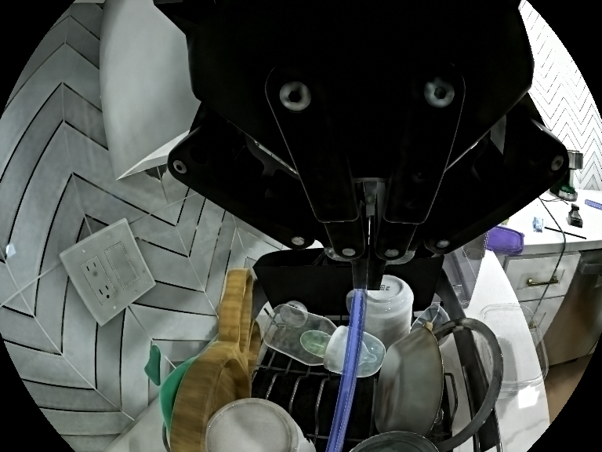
Question: Depth estimate for the brown wooden board at column 201, row 398, please. Measure in mm.
Answer: About 104 mm.

Question: How far apart, point to point, are the point at column 368, row 103 and the brown wooden board at column 201, row 398 in mm?
Answer: About 173 mm.

Question: Is the point at column 295, row 186 less than 180 mm from the camera?
Answer: Yes.

Question: Between the point at column 479, row 329 and the point at column 295, row 186, how far is it in mm?
Answer: About 215 mm.

Question: Identify the one closer to the camera: the point at column 284, row 71 or the point at column 98, row 168.
Answer: The point at column 284, row 71.

Question: the depth at the point at column 131, row 68 in mm?
Answer: About 147 mm.

Question: Estimate the distance between the camera and the point at column 399, row 384. Measure in mm.
Answer: About 136 mm.

Question: Give the depth of the point at column 479, row 329 relative to the camera. Measure in mm.
Answer: About 145 mm.

